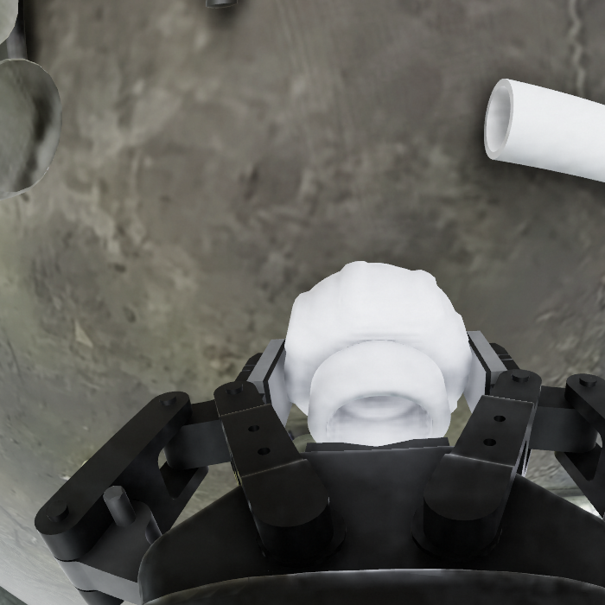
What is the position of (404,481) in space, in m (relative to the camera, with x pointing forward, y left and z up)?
(0.072, -0.018, -0.033)

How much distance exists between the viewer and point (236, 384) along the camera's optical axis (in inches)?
4.56

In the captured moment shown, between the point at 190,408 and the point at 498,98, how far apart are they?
0.154 metres

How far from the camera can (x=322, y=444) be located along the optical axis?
0.090 m

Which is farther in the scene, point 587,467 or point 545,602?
point 587,467

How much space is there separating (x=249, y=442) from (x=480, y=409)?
48 mm

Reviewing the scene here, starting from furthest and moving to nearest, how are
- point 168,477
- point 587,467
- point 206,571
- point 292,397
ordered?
point 292,397 > point 168,477 > point 587,467 > point 206,571

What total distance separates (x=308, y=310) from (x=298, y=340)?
0.036 feet

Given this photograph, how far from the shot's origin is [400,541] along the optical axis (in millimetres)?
58

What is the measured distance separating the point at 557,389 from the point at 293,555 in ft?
0.285

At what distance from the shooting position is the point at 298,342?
129mm

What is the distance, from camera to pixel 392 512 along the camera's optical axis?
0.065m

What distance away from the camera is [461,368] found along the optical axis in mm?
127

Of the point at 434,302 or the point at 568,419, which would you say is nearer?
the point at 568,419

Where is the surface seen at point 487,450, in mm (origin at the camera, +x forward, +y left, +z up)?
(68, -32, -27)

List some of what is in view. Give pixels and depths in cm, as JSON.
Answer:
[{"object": "white union fitting", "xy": [349, 337], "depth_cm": 12.4}, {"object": "white pipe", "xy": [589, 125], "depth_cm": 11.8}]

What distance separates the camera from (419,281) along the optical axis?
0.131 m

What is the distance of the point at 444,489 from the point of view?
0.188ft
